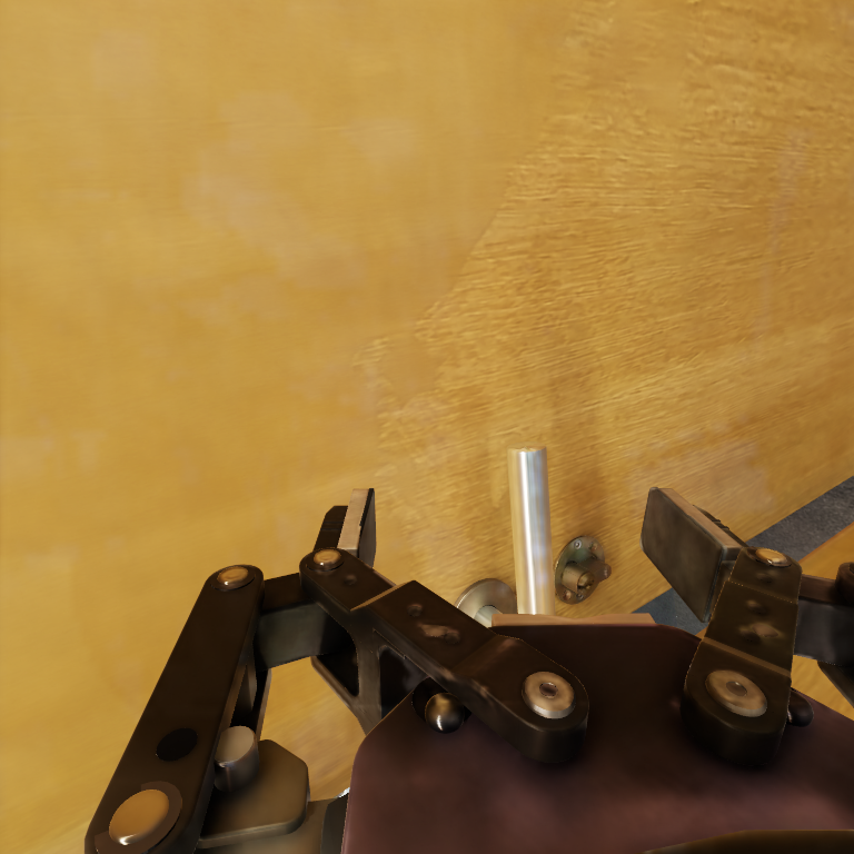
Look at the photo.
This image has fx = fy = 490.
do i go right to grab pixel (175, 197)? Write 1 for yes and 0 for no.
0
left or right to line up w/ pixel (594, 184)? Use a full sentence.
With the gripper as reference, pixel (594, 184) sits to the right.
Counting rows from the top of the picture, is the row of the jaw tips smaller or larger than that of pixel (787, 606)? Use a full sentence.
The row number is smaller for the jaw tips.
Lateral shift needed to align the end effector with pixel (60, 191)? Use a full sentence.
The left/right gap between the gripper fingers and pixel (60, 191) measures 0.154 m left.
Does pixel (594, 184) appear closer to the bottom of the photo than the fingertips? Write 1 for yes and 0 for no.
0.
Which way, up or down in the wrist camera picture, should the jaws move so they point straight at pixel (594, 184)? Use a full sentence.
To be aimed dead at pixel (594, 184), I should move in my camera view up.
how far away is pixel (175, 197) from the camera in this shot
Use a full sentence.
The range from the camera to pixel (175, 197) is 0.191 m.
